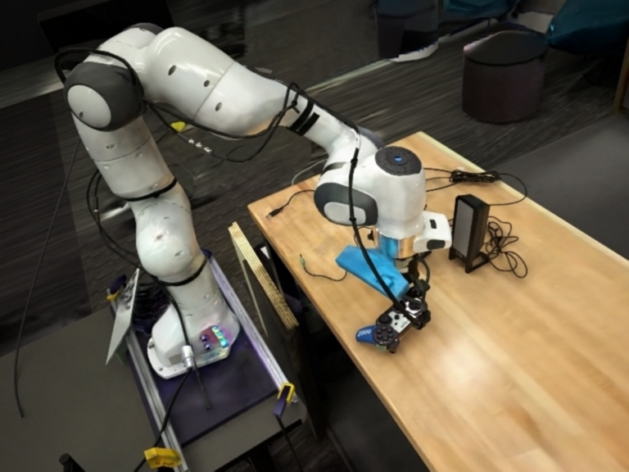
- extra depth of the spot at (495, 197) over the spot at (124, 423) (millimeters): 180
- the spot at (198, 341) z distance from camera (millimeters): 1162
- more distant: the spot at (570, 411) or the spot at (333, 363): spot at (333, 363)
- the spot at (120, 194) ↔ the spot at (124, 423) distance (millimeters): 522
